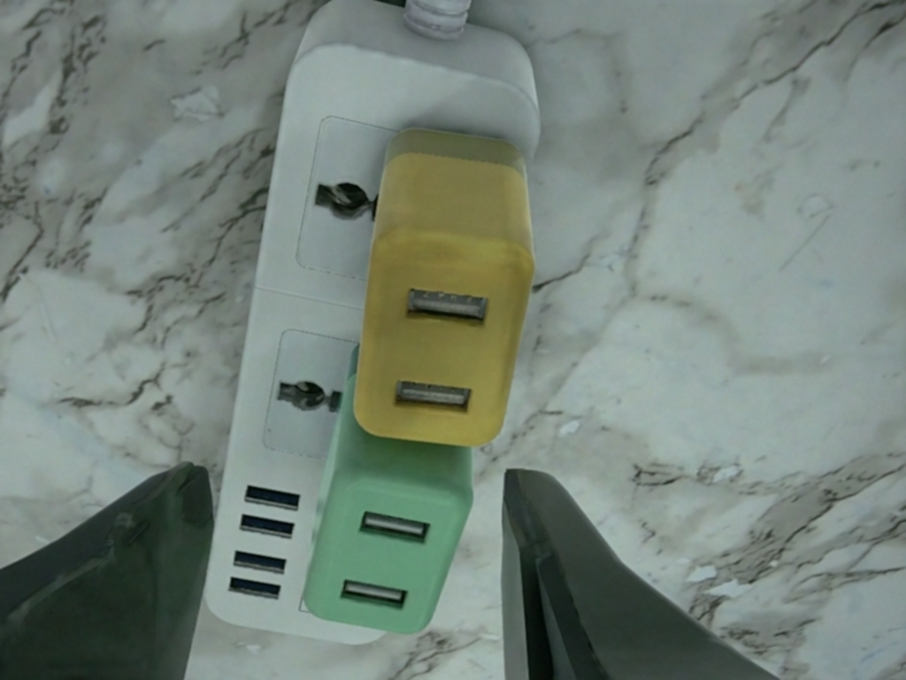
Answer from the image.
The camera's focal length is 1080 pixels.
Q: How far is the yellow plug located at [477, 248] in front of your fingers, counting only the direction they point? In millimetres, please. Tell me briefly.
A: Roughly 39 millimeters.
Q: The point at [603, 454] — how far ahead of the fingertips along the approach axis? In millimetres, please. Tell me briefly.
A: The point at [603, 454]: 85 millimeters.
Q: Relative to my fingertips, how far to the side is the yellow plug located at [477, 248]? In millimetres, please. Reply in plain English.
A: For the yellow plug located at [477, 248]: 15 millimeters to the right.
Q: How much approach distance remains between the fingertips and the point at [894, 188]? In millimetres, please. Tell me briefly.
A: Something like 107 millimeters.
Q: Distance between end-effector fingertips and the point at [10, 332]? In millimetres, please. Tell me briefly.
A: Roughly 160 millimeters.
